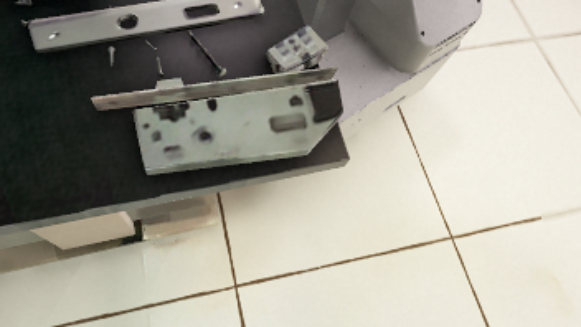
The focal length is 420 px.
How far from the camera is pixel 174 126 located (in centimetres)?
29.0

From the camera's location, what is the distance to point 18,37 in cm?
31.3

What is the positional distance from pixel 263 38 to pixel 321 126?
0.099 meters

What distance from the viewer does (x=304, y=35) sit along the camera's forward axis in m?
0.339

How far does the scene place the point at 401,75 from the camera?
39.45 inches

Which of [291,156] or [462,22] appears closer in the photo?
[291,156]

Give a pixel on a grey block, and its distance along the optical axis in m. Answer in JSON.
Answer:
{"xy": [301, 52], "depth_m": 0.332}

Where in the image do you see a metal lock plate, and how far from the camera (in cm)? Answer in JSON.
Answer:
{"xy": [175, 15], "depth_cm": 33.5}

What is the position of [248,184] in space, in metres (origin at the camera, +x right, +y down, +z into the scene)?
(-0.032, 0.014, 0.312)

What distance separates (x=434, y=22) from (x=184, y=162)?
794 millimetres

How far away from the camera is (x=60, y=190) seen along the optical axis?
0.277 m

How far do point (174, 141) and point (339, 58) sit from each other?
766 millimetres

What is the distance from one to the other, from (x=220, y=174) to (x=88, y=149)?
0.312 ft

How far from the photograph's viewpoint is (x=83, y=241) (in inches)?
36.10

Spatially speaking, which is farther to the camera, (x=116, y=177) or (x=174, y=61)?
(x=174, y=61)

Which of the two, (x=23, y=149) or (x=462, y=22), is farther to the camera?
(x=462, y=22)

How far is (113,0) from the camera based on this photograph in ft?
1.114

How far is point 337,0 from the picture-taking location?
86.8 cm

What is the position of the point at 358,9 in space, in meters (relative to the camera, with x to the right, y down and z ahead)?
(0.158, -0.365, 0.985)
